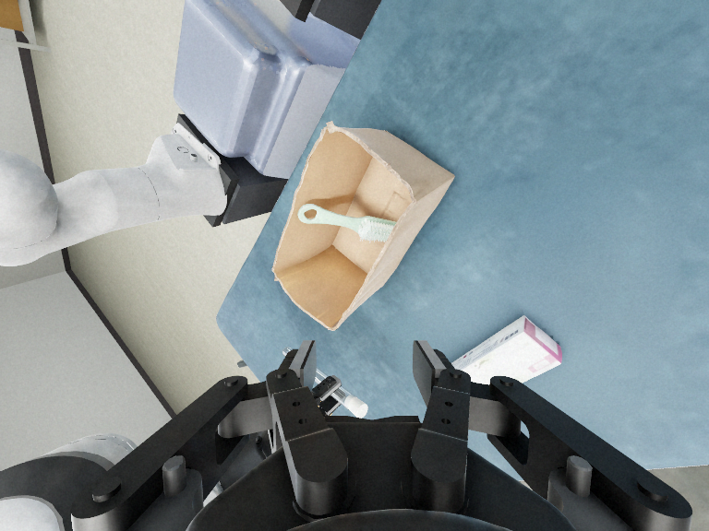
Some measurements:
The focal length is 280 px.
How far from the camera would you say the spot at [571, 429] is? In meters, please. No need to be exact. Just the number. 0.08
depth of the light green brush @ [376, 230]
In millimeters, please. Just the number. 424
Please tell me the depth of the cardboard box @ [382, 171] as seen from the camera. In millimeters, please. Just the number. 437
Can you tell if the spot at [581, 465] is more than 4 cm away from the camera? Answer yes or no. Yes.
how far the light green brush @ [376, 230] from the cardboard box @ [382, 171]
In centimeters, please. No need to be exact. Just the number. 10
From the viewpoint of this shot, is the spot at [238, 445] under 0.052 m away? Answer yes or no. No.
